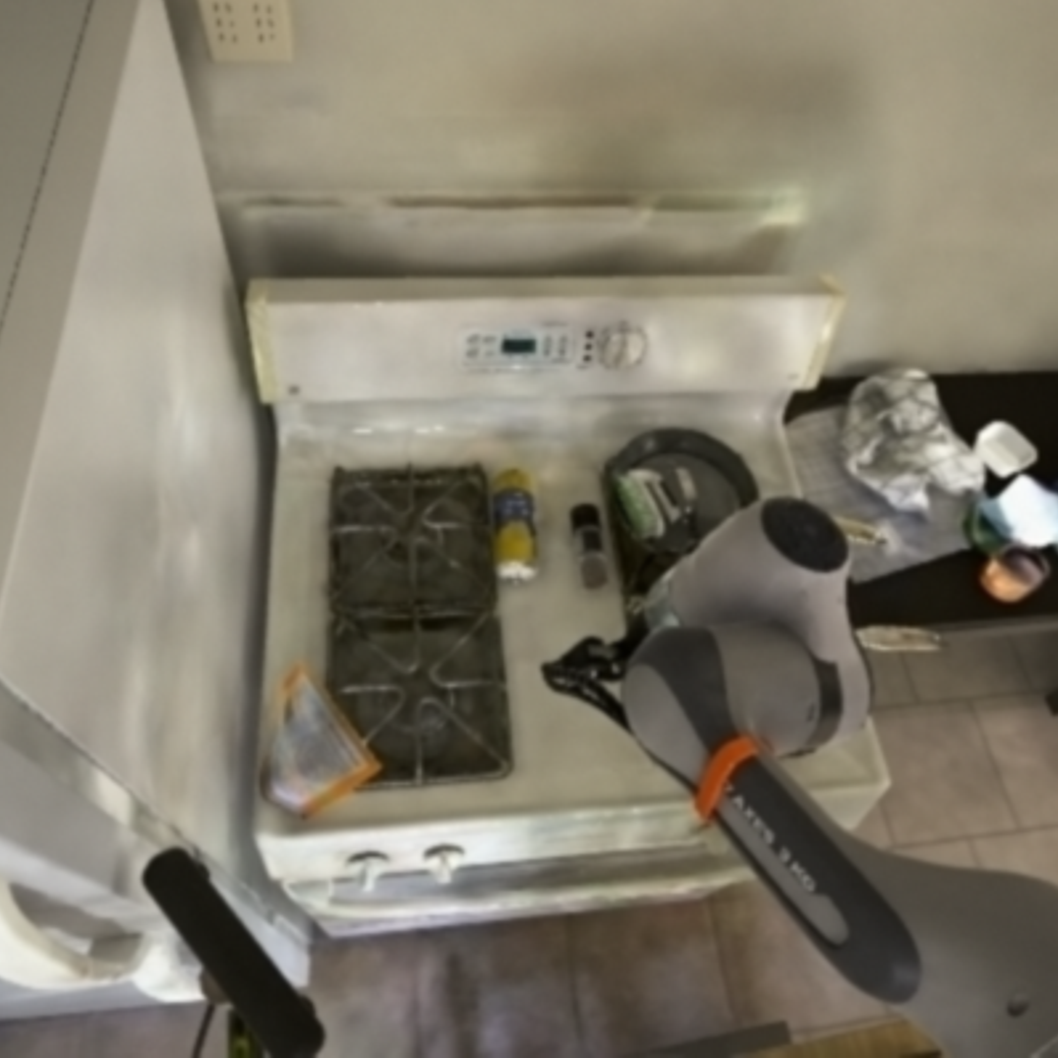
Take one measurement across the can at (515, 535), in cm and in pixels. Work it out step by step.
True size ≈ 15.2 cm
Opposite edges: (511, 469), (518, 580)
Size in pixels = √((518 − 511)² + (580 − 469)²) = 111 px
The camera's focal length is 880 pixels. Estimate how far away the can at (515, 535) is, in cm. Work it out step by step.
Depth = focal length × true size / size in pixels = 880 × 15.2 / 111 = 120.5 cm
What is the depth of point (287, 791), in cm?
96.9
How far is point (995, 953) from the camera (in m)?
0.44
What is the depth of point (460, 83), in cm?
106.1
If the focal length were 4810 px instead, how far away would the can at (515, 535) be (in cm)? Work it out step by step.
Depth = focal length × true size / size in pixels = 4810 × 15.2 / 111 = 658.7 cm
